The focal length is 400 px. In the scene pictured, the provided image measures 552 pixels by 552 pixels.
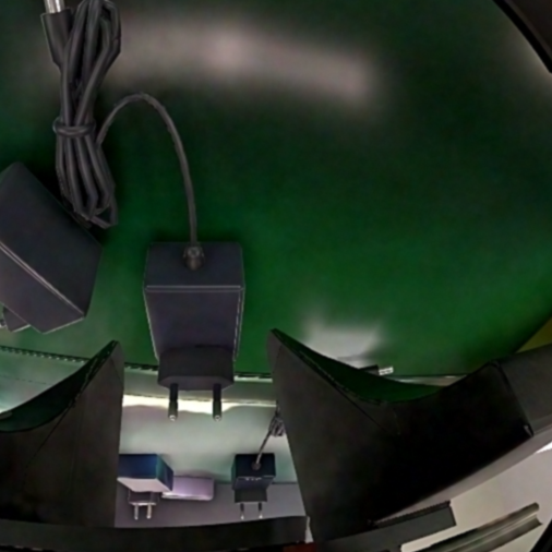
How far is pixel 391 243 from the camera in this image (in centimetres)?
18.1

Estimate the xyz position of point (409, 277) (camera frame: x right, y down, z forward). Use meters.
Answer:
(0.069, 0.001, 0.201)

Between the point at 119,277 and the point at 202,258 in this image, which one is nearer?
the point at 202,258

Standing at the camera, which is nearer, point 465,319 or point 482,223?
point 482,223

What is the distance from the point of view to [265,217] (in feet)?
0.53

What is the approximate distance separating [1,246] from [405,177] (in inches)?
5.87

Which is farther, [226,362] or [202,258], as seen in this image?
[226,362]

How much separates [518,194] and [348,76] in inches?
4.21

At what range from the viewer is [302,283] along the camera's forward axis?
193 mm

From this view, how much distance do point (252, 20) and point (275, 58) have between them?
0.01m

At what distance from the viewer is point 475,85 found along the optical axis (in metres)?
0.13

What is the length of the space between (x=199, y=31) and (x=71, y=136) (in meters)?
0.05

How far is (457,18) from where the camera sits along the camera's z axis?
107 mm

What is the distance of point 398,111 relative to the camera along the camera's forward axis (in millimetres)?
133

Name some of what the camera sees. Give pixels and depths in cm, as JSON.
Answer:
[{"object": "black power brick", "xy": [157, 479], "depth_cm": 34.0}]

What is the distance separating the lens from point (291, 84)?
0.12m

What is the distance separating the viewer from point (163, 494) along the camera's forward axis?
396 mm

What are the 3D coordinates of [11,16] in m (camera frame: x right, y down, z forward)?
(-0.077, -0.080, 0.085)
